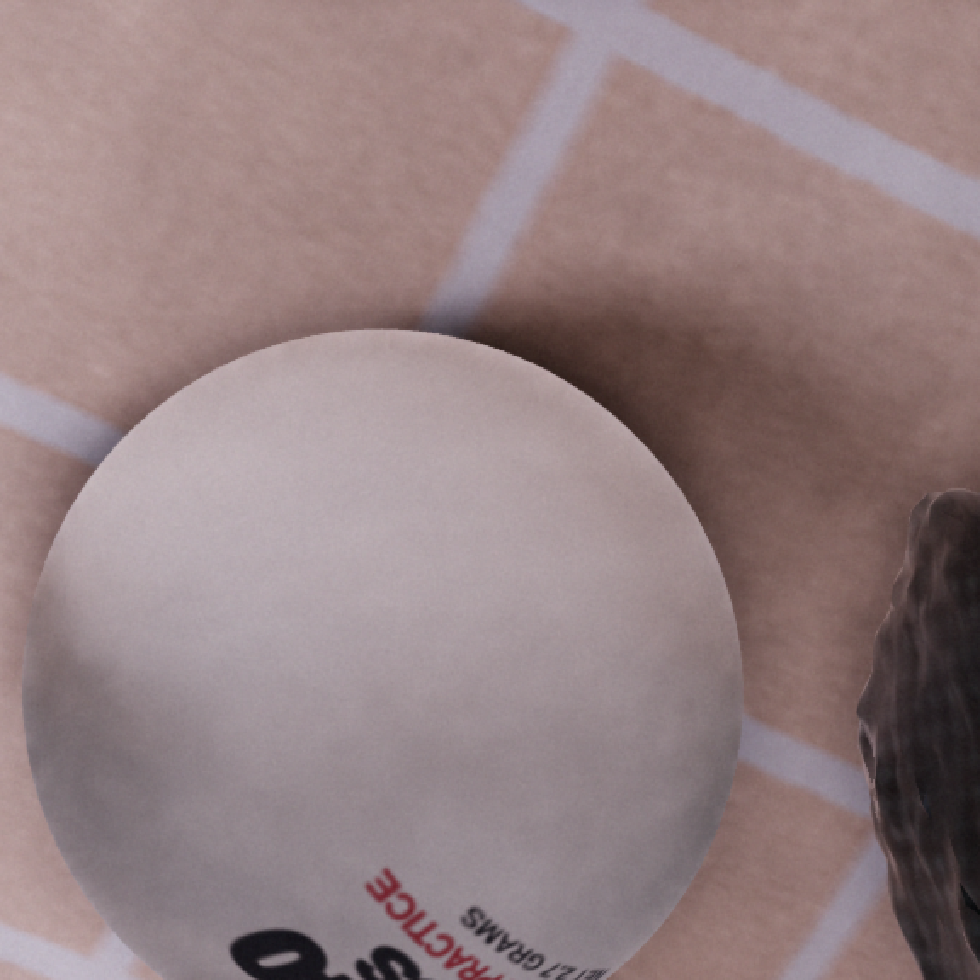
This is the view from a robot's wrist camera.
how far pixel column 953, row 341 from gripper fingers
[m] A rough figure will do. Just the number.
0.04

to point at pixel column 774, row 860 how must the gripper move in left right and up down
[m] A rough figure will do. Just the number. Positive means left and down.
[-0.03, +0.03]

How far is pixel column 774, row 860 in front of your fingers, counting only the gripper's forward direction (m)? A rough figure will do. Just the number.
0.01

